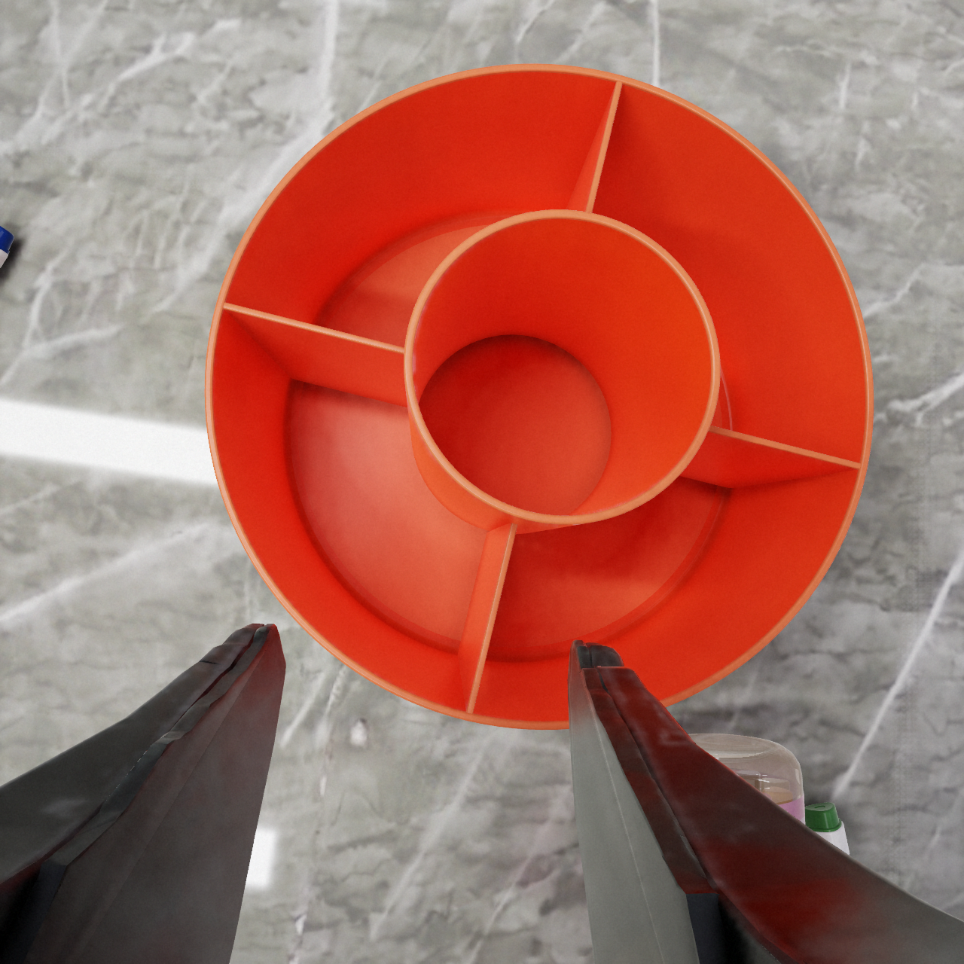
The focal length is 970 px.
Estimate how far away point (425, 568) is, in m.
0.282
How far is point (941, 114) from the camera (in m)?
0.330
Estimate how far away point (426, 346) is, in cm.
23.4
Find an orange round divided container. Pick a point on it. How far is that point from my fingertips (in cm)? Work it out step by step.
Where the fingertips would meet: pixel (417, 618), depth ≈ 13.8 cm
Orange round divided container: pixel (600, 346), depth ≈ 26.5 cm
Forward = object depth − fingertip depth = 26.5 − 13.8 = 12.7 cm
Right of the fingertips ≈ 4.2 cm
Down from the fingertips ≈ -5.6 cm
Total distance = √(forward² + right² + down²) = √(12.7² + 4.2² + (-5.6)²) = 14.5 cm
